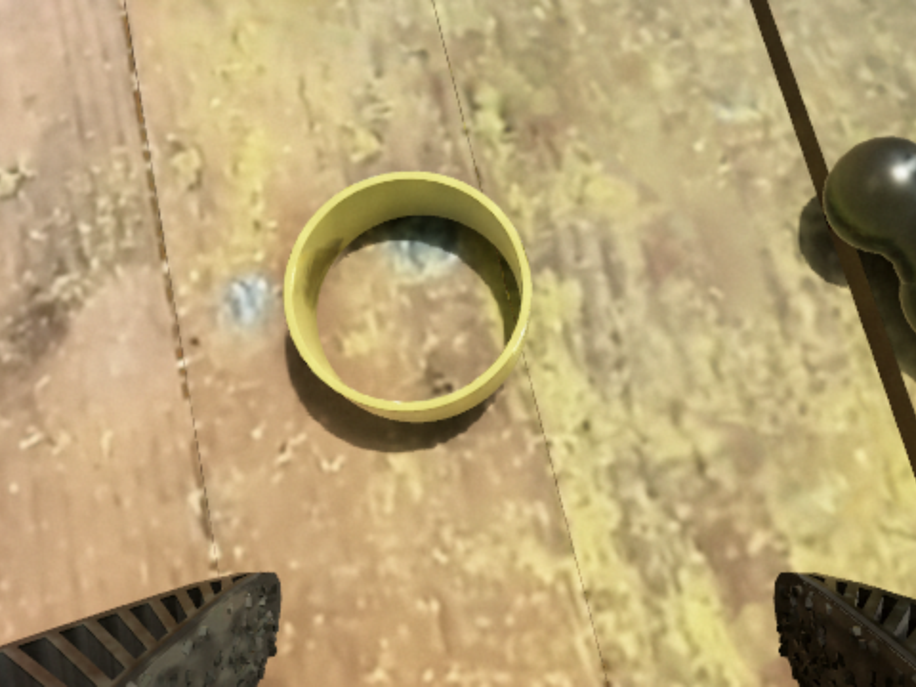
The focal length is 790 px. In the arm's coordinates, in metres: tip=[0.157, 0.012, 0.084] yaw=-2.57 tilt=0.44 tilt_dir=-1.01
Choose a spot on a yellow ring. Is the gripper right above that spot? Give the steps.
Yellow ring: pixel (334, 237)
Spot straight below the gripper: (522, 554)
Gap right in the image ~ -0.043 m
Gap up in the image ~ 0.070 m
Image right, in the arm's axes = (cos(yaw), sin(yaw)) = (cos(-2.57), sin(-2.57)) = (-0.841, -0.541)
Image up, in the arm's axes = (-sin(yaw), cos(yaw)) = (0.541, -0.841)
Move = gap right * image right + gap up * image up = -0.043 * (-0.841, -0.541) + 0.070 * (0.541, -0.841) = (0.074, -0.036) m
New position = tip + move = (0.157, 0.012) + (0.074, -0.036) = (0.231, -0.024) m
Length of the move = sqrt(0.074**2 + (-0.036)**2) = 0.082 m
Lined up (within 0.02 m)? 0.082 >= 0.02, so no
